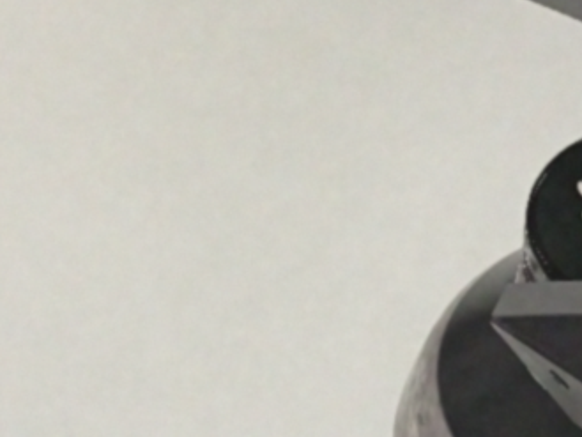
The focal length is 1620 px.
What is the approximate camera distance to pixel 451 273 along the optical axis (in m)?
0.448

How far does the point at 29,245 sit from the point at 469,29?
0.149 m

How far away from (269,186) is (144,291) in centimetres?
4.9

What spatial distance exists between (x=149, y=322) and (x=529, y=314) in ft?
0.743

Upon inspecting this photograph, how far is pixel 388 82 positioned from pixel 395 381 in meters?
0.103

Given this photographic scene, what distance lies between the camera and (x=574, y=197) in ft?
0.810

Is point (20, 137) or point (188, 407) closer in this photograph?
point (188, 407)

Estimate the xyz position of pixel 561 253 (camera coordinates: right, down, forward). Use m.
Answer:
(0.040, 0.005, 0.241)

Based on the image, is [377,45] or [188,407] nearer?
[188,407]

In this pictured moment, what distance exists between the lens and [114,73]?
0.499 meters

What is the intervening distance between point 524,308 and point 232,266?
0.742ft

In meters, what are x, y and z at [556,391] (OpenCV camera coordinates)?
(0.040, 0.026, 0.241)

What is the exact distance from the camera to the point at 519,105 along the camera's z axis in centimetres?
47.9

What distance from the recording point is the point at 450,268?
44.9 centimetres

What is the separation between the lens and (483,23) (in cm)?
49.8

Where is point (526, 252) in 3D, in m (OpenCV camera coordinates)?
(0.036, 0.005, 0.249)

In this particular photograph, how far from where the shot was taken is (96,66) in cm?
50.1

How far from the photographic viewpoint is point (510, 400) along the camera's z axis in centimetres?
26.9

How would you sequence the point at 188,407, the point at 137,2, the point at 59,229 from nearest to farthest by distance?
the point at 188,407 → the point at 59,229 → the point at 137,2

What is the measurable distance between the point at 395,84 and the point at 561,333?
0.875 ft

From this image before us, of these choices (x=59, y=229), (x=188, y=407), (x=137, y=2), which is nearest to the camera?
(x=188, y=407)

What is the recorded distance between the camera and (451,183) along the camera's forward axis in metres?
0.465
